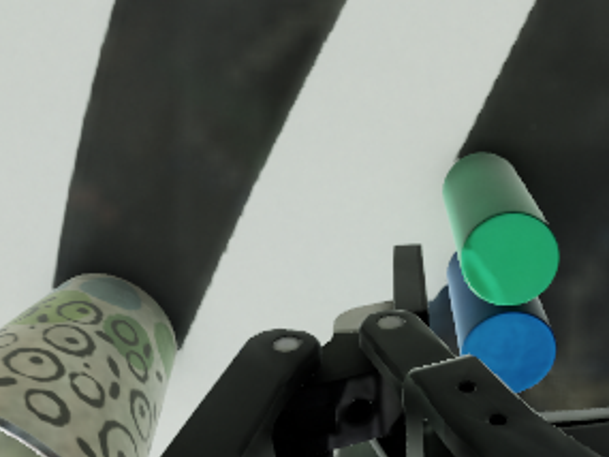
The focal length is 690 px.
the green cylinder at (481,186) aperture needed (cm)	2.6
